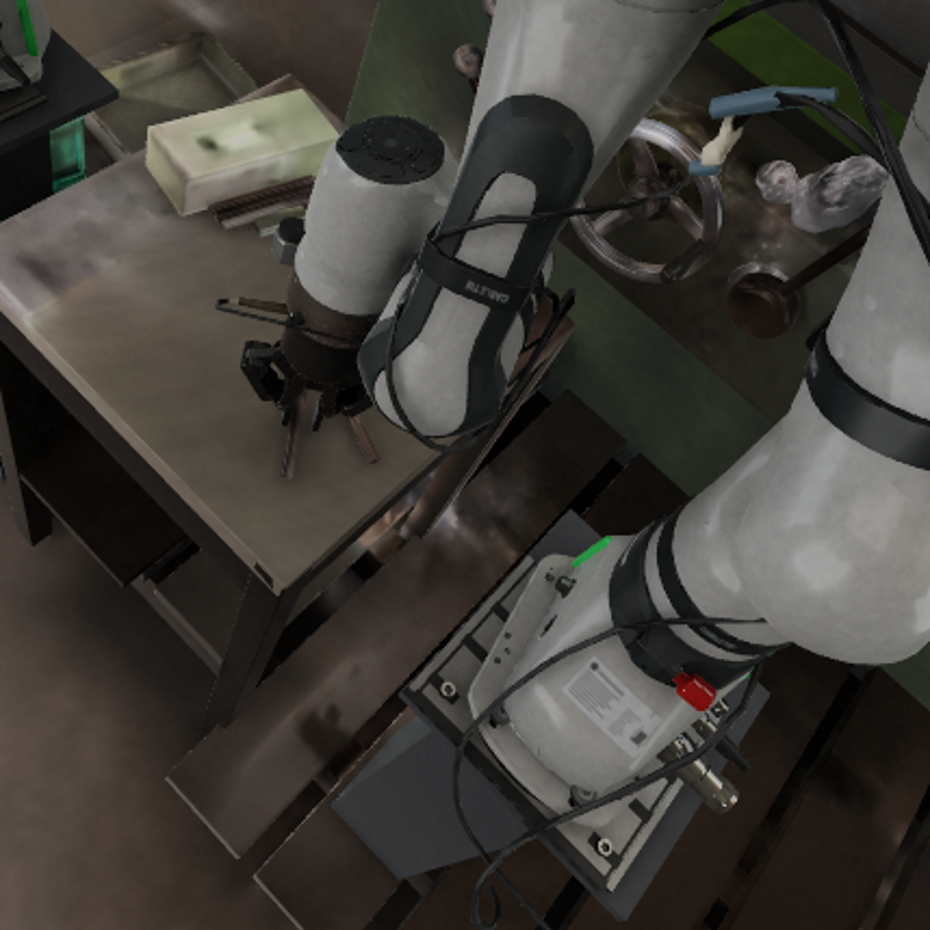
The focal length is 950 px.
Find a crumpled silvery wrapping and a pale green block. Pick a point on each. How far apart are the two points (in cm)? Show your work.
Crumpled silvery wrapping: pixel (859, 183), depth ≈ 98.5 cm
Pale green block: pixel (241, 155), depth ≈ 100.2 cm
Difference across the image ≈ 64.6 cm
Depth difference = 100.2 − 98.5 = 1.7 cm
Straight-line distance = √(difference across the image² + depth difference²) = √(64.6² + 1.7²) = 64.6 cm
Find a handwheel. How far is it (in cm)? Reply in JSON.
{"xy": [681, 267], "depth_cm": 103.3}
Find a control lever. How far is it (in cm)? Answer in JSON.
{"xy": [748, 298], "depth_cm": 111.8}
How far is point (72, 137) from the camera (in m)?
1.657
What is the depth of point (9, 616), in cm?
145.8
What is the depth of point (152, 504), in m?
1.322
